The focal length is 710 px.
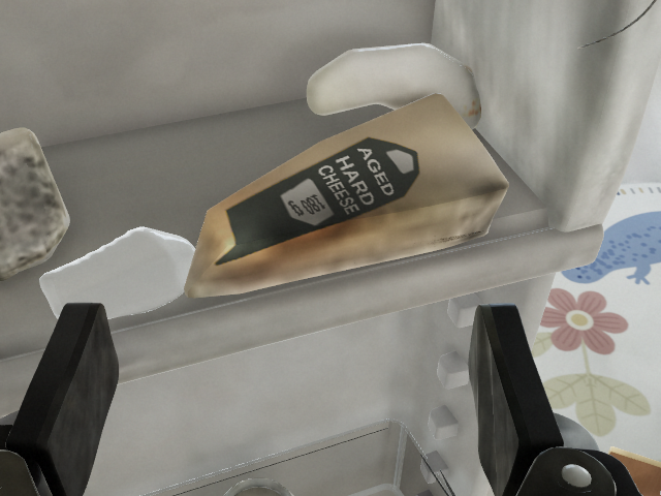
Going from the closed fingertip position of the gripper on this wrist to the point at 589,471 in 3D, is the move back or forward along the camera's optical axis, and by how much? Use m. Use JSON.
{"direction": "back", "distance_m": 0.049}

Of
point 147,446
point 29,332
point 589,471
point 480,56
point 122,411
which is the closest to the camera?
point 589,471

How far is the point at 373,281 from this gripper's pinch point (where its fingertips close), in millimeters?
113

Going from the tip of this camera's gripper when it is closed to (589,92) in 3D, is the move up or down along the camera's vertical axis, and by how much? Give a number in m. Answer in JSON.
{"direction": "up", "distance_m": 0.066}

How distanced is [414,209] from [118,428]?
30.1cm

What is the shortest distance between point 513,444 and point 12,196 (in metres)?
0.200

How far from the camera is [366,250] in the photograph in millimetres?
261

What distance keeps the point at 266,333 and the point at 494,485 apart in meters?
0.142

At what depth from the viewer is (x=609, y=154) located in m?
0.264

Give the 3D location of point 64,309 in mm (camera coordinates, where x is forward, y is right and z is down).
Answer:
(141, -53, 12)

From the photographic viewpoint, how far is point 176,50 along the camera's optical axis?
1.032 ft

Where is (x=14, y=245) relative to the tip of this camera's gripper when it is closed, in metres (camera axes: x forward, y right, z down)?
(0.094, -0.104, -0.012)

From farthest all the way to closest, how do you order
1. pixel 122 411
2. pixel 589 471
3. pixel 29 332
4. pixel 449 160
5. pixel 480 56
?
pixel 122 411 > pixel 480 56 > pixel 449 160 > pixel 29 332 > pixel 589 471

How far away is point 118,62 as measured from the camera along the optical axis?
30.9cm

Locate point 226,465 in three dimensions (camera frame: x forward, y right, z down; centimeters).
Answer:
(54.2, -7.9, 16.5)

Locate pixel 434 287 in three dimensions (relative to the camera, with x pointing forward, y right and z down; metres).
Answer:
(0.278, 0.040, 0.015)

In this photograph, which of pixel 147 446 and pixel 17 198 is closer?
pixel 17 198

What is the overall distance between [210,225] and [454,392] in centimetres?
29.3

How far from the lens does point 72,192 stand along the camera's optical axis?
0.981ft

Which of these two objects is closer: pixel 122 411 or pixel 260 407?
pixel 122 411

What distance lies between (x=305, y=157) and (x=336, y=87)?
45 mm

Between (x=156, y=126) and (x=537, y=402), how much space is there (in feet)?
0.842

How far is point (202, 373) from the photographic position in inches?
18.15

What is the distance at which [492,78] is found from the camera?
310 mm

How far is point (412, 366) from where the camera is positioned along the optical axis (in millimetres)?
533

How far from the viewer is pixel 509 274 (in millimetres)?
288

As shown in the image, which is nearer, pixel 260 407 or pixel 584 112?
pixel 584 112
